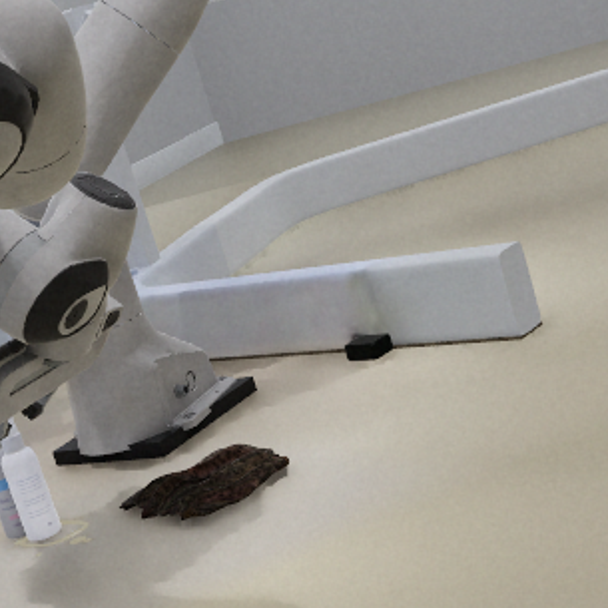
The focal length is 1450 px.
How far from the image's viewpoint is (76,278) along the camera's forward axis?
4.183ft

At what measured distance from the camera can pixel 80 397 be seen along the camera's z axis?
1691 millimetres

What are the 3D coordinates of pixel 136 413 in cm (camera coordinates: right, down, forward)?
(-19.5, 12.7, 167.7)

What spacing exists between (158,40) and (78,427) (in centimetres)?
46.3

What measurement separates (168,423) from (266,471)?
258mm

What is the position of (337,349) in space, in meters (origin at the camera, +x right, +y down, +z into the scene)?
(0.043, 0.060, 1.880)

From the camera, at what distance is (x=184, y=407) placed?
172.6cm

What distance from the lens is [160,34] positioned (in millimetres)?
1617

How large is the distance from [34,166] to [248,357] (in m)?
0.960

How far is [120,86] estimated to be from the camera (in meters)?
1.616

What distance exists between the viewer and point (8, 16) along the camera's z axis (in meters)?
0.981

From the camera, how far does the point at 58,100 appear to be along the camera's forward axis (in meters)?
1.014

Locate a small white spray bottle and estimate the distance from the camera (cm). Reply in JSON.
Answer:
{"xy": [38, 515], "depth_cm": 149.4}

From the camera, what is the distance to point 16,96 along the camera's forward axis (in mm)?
903

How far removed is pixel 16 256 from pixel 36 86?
0.300 meters
